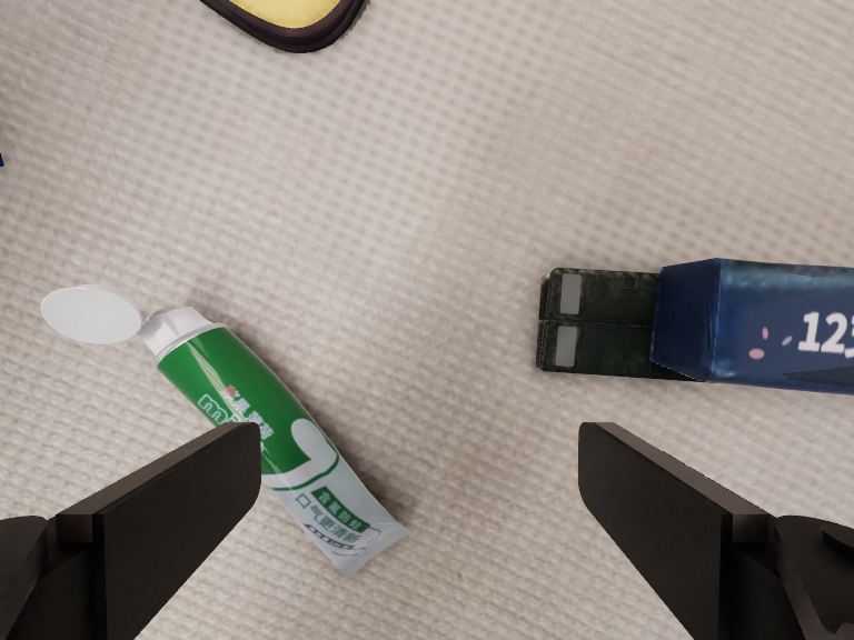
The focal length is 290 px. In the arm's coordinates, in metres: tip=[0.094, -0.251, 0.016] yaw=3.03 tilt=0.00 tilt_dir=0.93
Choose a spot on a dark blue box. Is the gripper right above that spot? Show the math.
Dark blue box: at (808, 307)
Spot straight below the gripper: (424, 371)
Error right in the image ≈ 0.174 m
Error up in the image ≈ 0.042 m
Image right, in the arm's axes = (cos(yaw), sin(yaw)) = (cos(3.03), sin(3.03)) = (-0.994, 0.111)
Image up, in the arm's axes = (-sin(yaw), cos(yaw)) = (-0.111, -0.994)
Move = error right · image right + error up · image up = 0.174 · (-0.994, 0.111) + 0.042 · (-0.111, -0.994) = (-0.178, -0.022) m
New position = tip + move = (0.094, -0.251) + (-0.178, -0.022) = (-0.084, -0.273) m
Length of the move = √((-0.178)² + (-0.022)²) = 0.179 m
Lined up (within 0.02 m)? 0.179 ≥ 0.02, so no
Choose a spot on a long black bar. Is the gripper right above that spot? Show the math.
Long black bar: at (591, 318)
Spot straight below the gripper: (424, 371)
Error right in the image ≈ 0.098 m
Error up in the image ≈ 0.035 m
Image right, in the arm's axes = (cos(yaw), sin(yaw)) = (cos(3.03), sin(3.03)) = (-0.994, 0.111)
Image up, in the arm's axes = (-sin(yaw), cos(yaw)) = (-0.111, -0.994)
Move = error right · image right + error up · image up = 0.098 · (-0.994, 0.111) + 0.035 · (-0.111, -0.994) = (-0.101, -0.024) m
New position = tip + move = (0.094, -0.251) + (-0.101, -0.024) = (-0.007, -0.275) m
Length of the move = √((-0.101)² + (-0.024)²) = 0.104 m
Lined up (within 0.02 m)? 0.104 ≥ 0.02, so no
